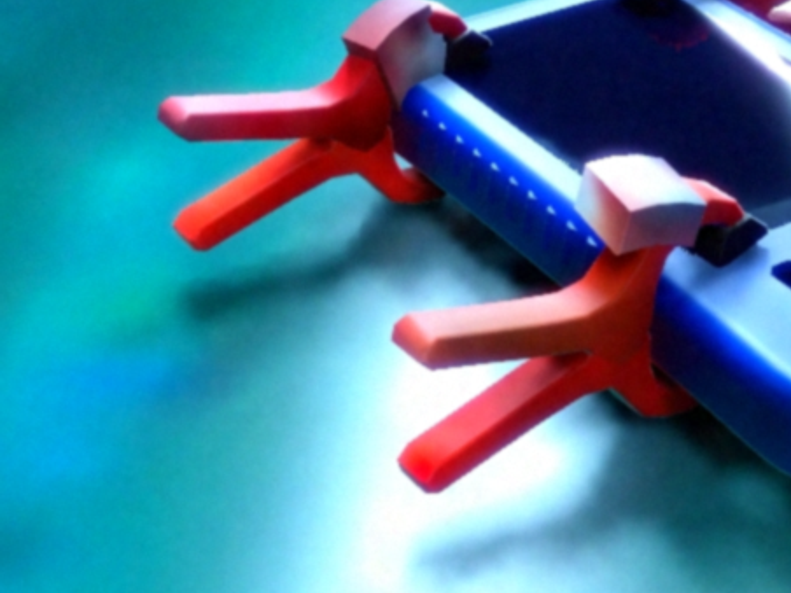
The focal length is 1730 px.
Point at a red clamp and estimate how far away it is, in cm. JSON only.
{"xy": [573, 341], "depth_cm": 36.6}
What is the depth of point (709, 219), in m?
0.38
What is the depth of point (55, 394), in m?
0.41
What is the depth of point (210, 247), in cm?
44.5
